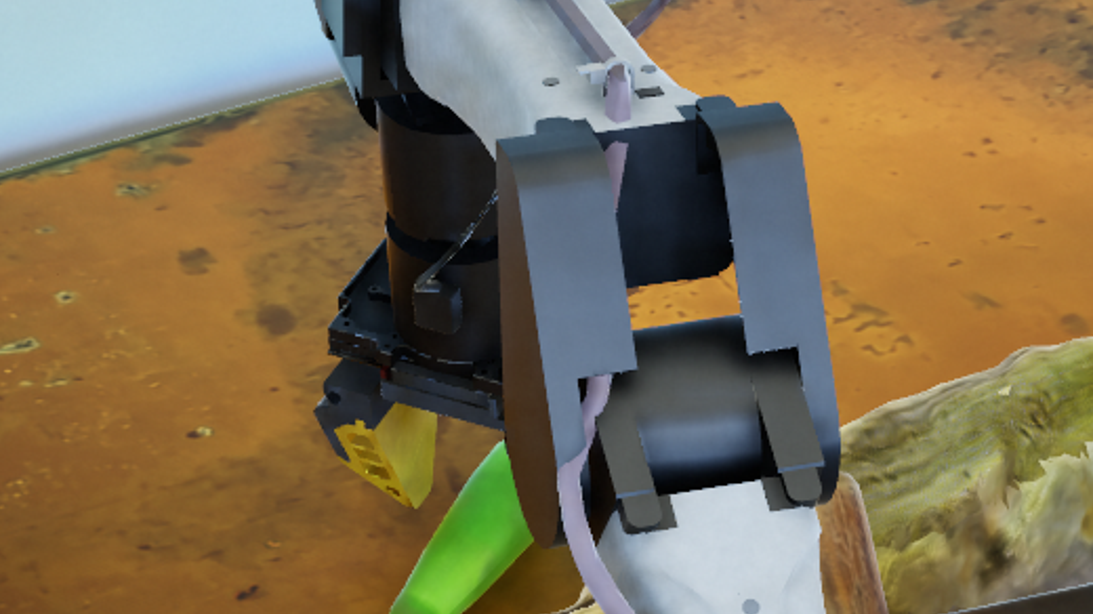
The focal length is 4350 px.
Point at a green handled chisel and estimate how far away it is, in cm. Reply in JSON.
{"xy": [465, 570], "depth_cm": 166.1}
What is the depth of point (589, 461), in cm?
132.4
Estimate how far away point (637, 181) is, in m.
1.34
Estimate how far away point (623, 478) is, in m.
1.30
